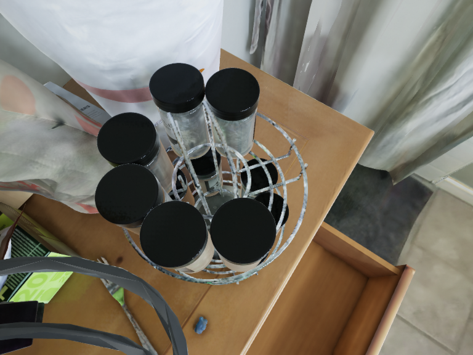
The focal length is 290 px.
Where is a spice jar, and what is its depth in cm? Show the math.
Position in the image: (247, 233)
Edge pixels: (219, 255), (266, 207)
Apparent size = sqrt((266 - 219)^2 + (255 - 207)^2) = 67 px
Real size ≈ 4.5 cm
Depth = focal length * real size / apparent size = 290 * 4.5 / 67 = 19.5 cm
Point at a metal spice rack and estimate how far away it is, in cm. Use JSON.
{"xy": [215, 203], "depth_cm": 43.6}
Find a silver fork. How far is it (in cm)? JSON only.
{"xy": [113, 289], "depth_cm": 40.1}
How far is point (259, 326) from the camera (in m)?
0.389
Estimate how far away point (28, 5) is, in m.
0.201
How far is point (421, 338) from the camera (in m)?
1.168
